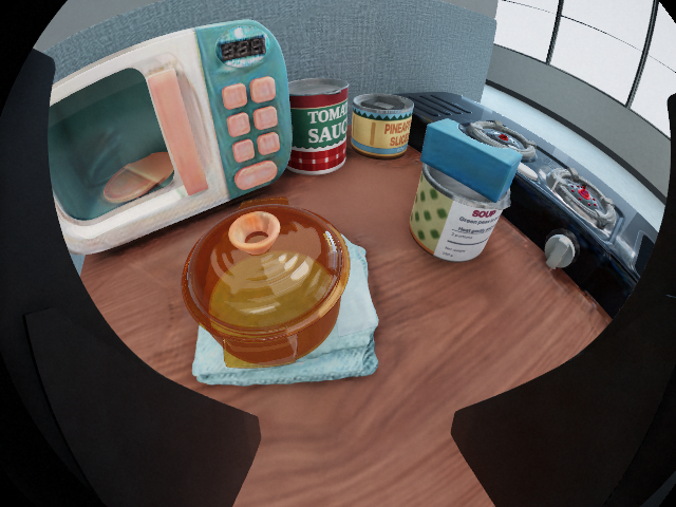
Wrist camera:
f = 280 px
[request] Tell me the depth offset from the orange pot near (292, 346) to the stove knob near (562, 254). Give it in cm. Just the number.
[reply] 6.9
[request] Tell me the depth offset from the orange cookware near (238, 295) to the teal toy microwave near (189, 86). Give it in cm. Just the number.
[reply] 3.5
[request] Tell me the depth offset from the spot at (191, 149) to the pineapple can near (372, 137). Give it in cm. Just the number.
[reply] 10.9
